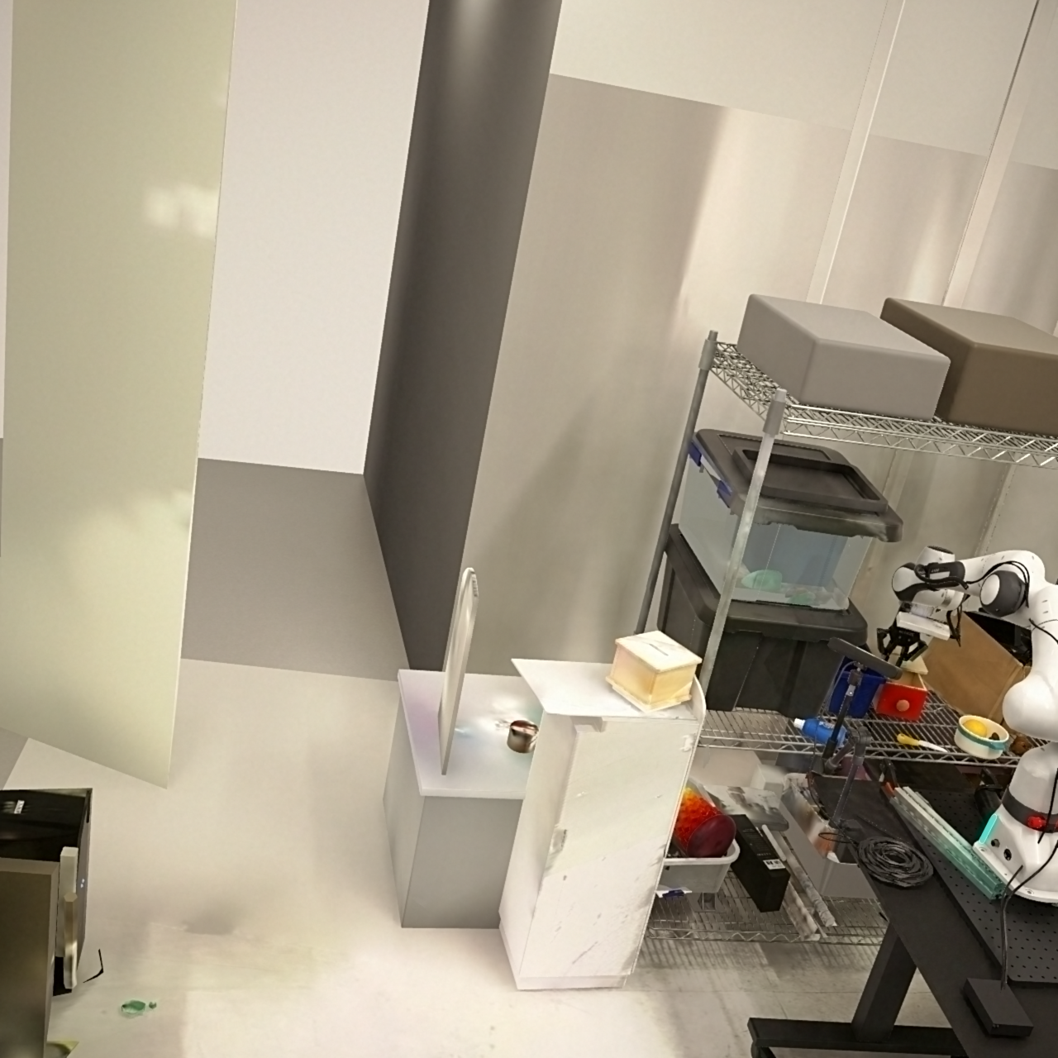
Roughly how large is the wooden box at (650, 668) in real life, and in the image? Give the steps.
Actual span ~ 21.2 cm
Edges: (617, 647), (690, 694)
Apparent span = sqrt((690 - 617)**2 + (694 - 647)**2) = 87 px
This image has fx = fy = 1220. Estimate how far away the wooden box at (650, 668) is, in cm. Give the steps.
Distance from the camera = focal length * actual span / apparent span = 1220 * 21.2 / 87 = 297.3 cm
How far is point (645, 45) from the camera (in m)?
3.269
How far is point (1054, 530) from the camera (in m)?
3.844
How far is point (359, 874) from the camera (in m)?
3.390
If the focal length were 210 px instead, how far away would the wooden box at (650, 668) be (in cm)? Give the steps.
Distance from the camera = focal length * actual span / apparent span = 210 * 21.2 / 87 = 51.2 cm
